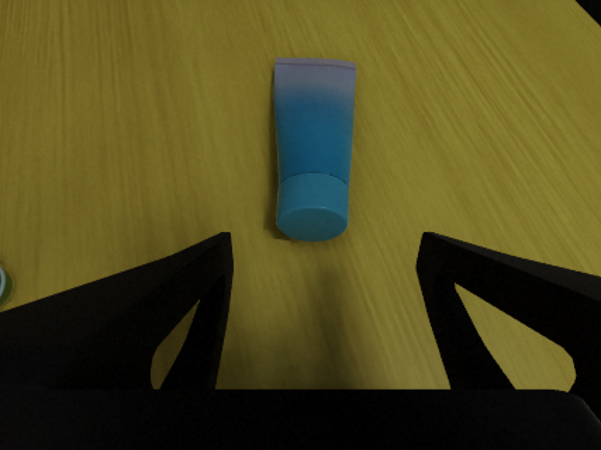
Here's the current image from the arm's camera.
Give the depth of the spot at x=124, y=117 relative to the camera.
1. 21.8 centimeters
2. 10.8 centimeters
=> 1.
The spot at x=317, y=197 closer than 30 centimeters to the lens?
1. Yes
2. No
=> 1.
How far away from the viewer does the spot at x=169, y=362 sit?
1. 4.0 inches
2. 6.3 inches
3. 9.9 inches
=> 2.
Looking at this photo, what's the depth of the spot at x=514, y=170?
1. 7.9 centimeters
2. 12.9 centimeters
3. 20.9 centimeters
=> 3.
